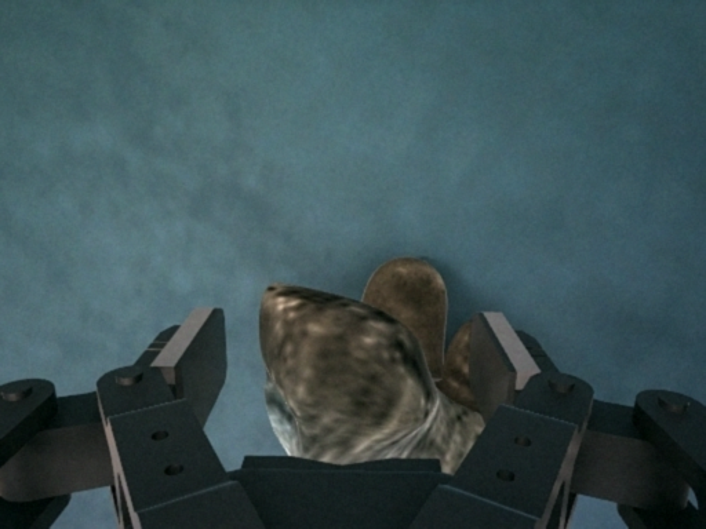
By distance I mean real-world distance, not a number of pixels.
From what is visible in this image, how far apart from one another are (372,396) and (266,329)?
3.4cm

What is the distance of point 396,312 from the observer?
0.193 metres

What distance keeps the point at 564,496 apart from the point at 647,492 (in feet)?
0.084

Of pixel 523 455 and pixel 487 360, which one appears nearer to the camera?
pixel 523 455

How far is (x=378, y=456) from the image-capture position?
16.1 cm

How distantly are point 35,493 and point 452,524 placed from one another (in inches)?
3.21

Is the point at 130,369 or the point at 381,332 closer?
the point at 130,369

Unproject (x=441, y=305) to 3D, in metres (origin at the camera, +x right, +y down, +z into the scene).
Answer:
(0.031, 0.014, 0.197)

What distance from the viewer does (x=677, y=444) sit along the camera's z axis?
0.093 meters

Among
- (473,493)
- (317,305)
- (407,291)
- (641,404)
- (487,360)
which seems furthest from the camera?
(407,291)

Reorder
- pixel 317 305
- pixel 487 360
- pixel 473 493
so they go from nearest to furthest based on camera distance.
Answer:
pixel 473 493 < pixel 487 360 < pixel 317 305

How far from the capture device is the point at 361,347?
155mm

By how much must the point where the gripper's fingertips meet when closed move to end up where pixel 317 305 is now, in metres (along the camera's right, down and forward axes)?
(-0.008, -0.010, 0.002)

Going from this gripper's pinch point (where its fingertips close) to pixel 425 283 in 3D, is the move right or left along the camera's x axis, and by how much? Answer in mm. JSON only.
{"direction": "right", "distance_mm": 26}

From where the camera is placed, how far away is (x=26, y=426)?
0.321ft

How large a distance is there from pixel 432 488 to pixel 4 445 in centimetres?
6.8

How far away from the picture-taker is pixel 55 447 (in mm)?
104

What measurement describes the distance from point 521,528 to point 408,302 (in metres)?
0.130

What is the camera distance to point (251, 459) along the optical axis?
0.297 ft

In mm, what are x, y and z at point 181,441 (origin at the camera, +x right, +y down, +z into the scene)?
(-25, 26, 83)

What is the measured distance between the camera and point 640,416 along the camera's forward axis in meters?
0.104

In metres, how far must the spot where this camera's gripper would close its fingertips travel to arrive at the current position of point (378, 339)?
0.008

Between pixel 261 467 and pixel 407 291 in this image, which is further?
pixel 407 291

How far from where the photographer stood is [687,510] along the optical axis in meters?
0.106

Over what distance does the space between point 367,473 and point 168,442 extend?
0.029 metres

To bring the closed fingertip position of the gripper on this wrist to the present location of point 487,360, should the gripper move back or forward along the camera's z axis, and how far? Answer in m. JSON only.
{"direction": "back", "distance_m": 0.019}

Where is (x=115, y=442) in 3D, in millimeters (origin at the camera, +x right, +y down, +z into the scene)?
(-34, 26, 83)
